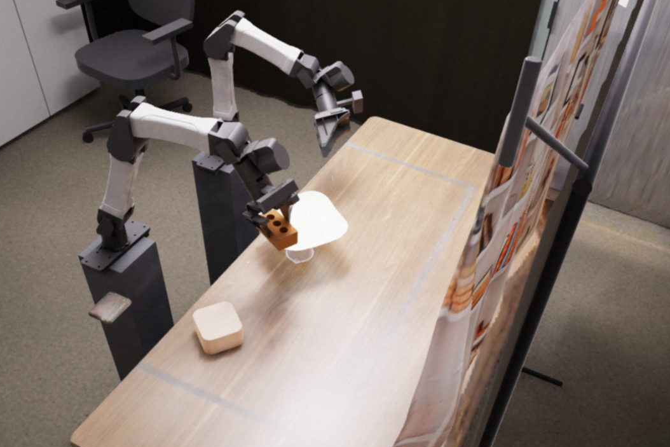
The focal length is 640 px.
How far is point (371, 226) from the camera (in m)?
1.876
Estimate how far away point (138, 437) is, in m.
1.339
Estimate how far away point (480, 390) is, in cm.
149.2
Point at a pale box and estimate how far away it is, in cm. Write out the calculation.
Location: (217, 330)
Edges: (211, 305), (226, 349)
Apparent size = √((226 - 211)² + (349 - 305)²) = 46 px
Real size ≈ 11.4 cm
Depth = focal length × real size / apparent size = 640 × 11.4 / 46 = 158.6 cm
